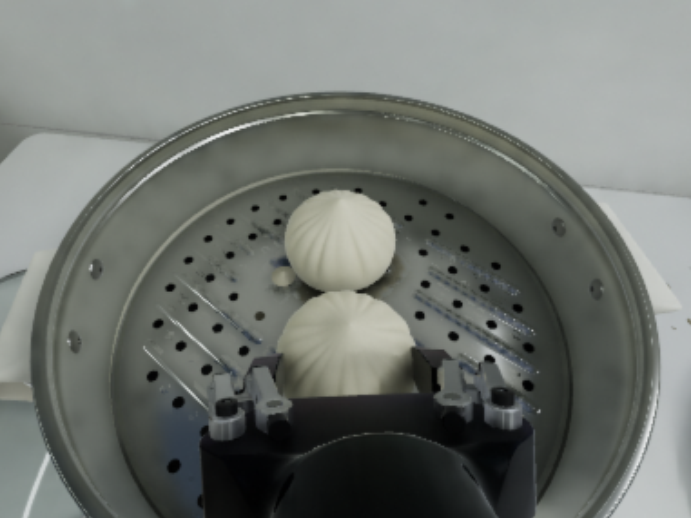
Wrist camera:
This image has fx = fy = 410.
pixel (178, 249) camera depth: 30 cm.
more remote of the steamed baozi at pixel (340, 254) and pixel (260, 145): Pixel (260, 145).
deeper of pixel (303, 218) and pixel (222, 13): Pixel (222, 13).
